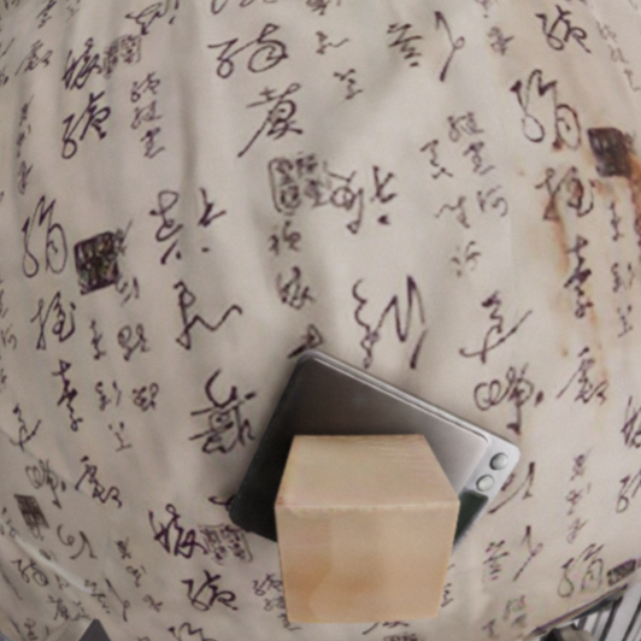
point-to-point distance the light wooden block at column 388, row 509–the point at column 633, row 489:
220 mm
depth gap the point at column 288, row 239 vs the light wooden block at column 388, row 509:
69 mm
depth at the point at column 103, row 392:
188 mm
depth to the point at column 258, row 343:
180 mm
depth at the point at column 209, row 203:
172 mm
camera range to the point at column 633, row 489:
175 mm
measured depth of the point at column 480, row 188:
167 mm
the point at column 401, row 39 depth from viewpoint:
159 mm
